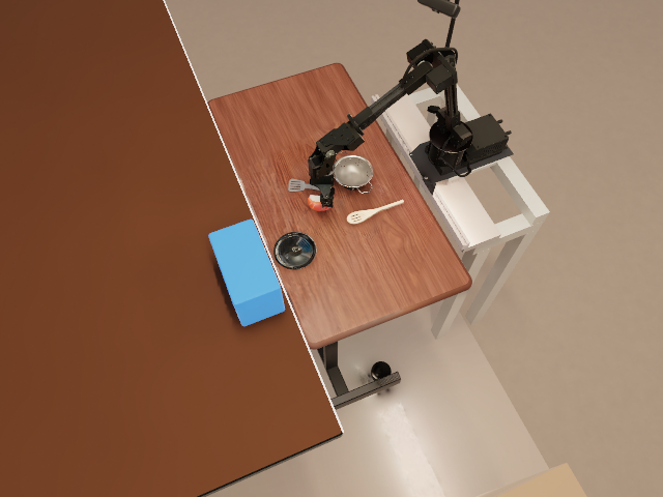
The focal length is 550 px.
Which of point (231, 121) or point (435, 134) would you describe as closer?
point (435, 134)

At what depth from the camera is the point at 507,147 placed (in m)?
1.39

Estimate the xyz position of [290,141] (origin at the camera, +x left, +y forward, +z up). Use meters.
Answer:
(0.105, 1.413, 0.275)

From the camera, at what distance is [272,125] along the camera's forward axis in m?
1.44

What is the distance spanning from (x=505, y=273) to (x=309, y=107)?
73.8 centimetres

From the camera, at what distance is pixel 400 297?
1.20 m

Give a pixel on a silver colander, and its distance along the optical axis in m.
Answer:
(355,179), 1.342 m

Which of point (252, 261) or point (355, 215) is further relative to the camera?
point (355, 215)

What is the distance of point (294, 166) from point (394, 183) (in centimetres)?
25.1

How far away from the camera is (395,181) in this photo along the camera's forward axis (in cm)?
135.1

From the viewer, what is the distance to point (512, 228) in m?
1.36

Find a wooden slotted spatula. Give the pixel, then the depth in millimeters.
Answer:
(361, 218), 1295 millimeters

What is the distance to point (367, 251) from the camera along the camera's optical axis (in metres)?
1.26

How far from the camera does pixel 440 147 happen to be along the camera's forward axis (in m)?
1.30

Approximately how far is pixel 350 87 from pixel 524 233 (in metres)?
0.60

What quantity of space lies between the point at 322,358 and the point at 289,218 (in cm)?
66.7

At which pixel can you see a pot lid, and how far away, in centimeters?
(295, 244), 126.3 centimeters

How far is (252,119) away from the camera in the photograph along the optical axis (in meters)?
1.45

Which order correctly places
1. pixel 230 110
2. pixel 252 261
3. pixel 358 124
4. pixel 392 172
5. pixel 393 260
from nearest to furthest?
pixel 252 261, pixel 358 124, pixel 393 260, pixel 392 172, pixel 230 110

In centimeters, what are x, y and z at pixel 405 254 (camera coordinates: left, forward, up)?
(-16.9, 125.4, -1.3)

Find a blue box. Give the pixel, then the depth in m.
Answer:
(233, 255), 1.020 m
